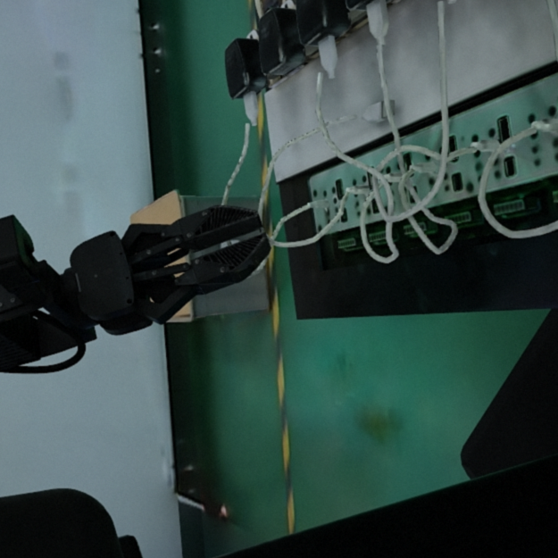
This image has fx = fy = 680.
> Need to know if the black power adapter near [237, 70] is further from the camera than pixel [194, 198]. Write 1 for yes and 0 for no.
0
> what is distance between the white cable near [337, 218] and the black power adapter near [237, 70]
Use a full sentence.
A straight line from the white cable near [337, 218] to the black power adapter near [237, 70] would be 19.5 cm long.
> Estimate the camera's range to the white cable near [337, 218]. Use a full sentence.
From where the picture was taken, the white cable near [337, 218] is about 56.2 cm away.
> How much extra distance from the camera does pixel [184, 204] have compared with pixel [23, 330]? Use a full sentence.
Compared with pixel [23, 330], pixel [184, 204] is farther from the lens by 159.4 cm.
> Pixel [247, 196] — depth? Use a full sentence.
Looking through the camera, pixel [247, 196] is about 233.2 cm away.
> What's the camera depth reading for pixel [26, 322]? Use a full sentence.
The camera is separated from pixel [26, 322] by 62.4 cm.
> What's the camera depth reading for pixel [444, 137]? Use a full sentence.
Pixel [444, 137] has a depth from the camera of 42.6 cm.
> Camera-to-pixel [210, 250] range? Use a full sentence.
The distance from the camera to pixel [210, 250] comes out to 224.8 cm.
